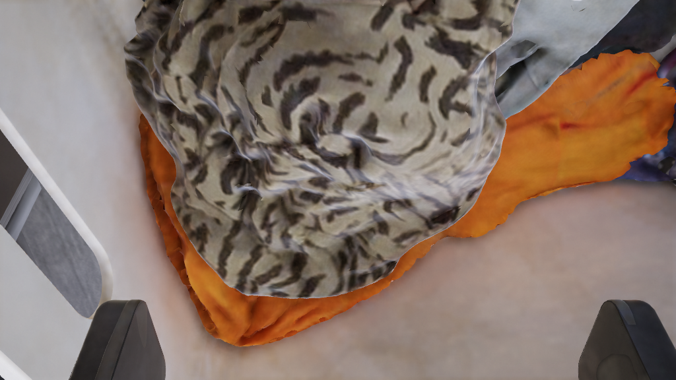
From the blue patterned cloth at (645, 163) to the point at (583, 188) it is 3.4 cm.
For the point at (228, 182) versus the blue patterned cloth at (645, 163), the deeper object is the blue patterned cloth at (645, 163).
As the crow flies, the point at (586, 323) to the point at (673, 265) is 5.3 cm.
Between the point at (137, 115) and the point at (195, 180), the lens is nearest to the point at (195, 180).
Along the camera's viewing axis, the point at (673, 265) is 28.8 cm out.
